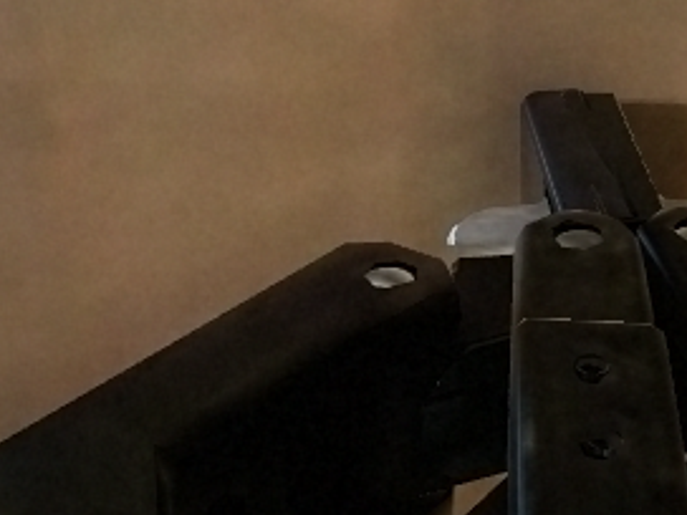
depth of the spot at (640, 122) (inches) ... 7.5
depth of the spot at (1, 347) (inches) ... 5.6
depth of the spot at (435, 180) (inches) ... 6.7
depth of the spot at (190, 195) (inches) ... 5.9
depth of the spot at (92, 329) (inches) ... 5.8
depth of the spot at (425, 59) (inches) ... 6.4
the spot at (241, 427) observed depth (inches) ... 4.4
